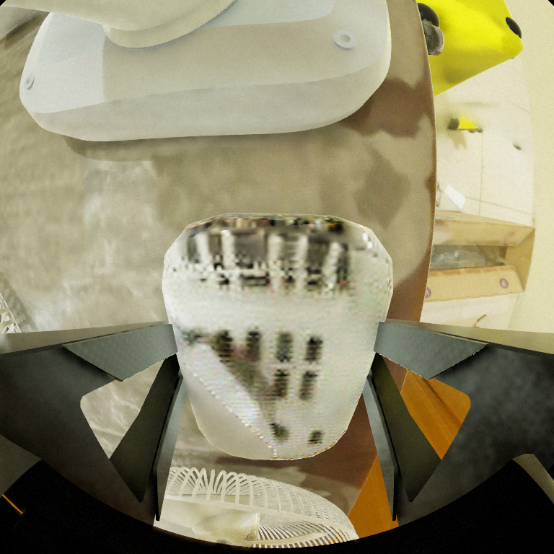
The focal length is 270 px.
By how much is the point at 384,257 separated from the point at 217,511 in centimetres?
20.2

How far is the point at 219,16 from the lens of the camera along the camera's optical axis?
0.048 metres

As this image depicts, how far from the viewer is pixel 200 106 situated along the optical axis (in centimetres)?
6.6

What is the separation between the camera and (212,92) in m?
0.061

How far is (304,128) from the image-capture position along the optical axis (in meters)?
0.088

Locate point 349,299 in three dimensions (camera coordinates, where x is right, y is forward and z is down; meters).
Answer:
(0.018, 0.063, 0.006)

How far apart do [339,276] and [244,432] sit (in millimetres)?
61

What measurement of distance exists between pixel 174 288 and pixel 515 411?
7.1 centimetres

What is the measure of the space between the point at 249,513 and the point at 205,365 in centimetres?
17.4

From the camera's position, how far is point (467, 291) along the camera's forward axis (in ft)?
1.637

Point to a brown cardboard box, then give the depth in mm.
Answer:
(443, 283), 512 mm

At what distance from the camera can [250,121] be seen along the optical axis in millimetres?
76

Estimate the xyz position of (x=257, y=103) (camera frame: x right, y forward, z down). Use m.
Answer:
(-0.006, 0.067, -0.051)

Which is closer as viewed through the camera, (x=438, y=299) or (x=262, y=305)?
(x=262, y=305)

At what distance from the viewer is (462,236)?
0.491 m

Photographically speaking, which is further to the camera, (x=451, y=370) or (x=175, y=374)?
(x=175, y=374)

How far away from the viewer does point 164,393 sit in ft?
0.223
